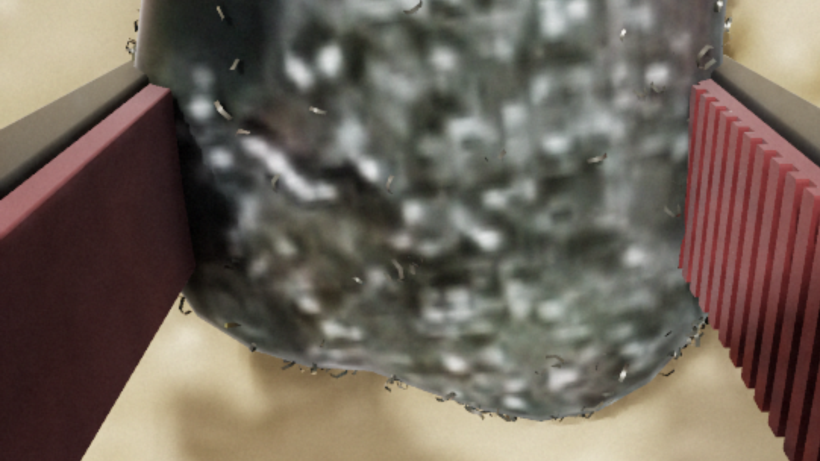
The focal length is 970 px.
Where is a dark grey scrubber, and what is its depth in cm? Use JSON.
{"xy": [369, 43], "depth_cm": 9.8}
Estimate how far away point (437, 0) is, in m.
0.097
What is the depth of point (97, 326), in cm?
8.1
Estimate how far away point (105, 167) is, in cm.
8.3
